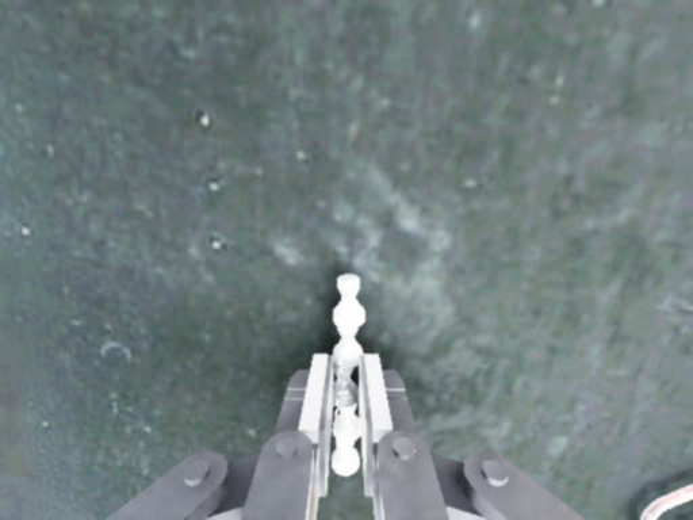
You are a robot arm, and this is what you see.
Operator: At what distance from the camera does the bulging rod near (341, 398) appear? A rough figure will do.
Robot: 12 centimetres
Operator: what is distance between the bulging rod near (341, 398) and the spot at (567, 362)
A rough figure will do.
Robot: 9 centimetres
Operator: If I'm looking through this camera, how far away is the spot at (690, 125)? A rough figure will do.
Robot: 11 centimetres
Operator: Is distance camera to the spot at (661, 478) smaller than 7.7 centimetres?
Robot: no
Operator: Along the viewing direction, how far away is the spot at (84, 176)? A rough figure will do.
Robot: 11 centimetres
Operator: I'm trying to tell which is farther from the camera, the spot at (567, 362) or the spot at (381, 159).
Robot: the spot at (567, 362)
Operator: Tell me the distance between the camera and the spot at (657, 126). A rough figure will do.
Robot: 11 centimetres
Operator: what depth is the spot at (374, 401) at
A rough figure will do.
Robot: 9 centimetres
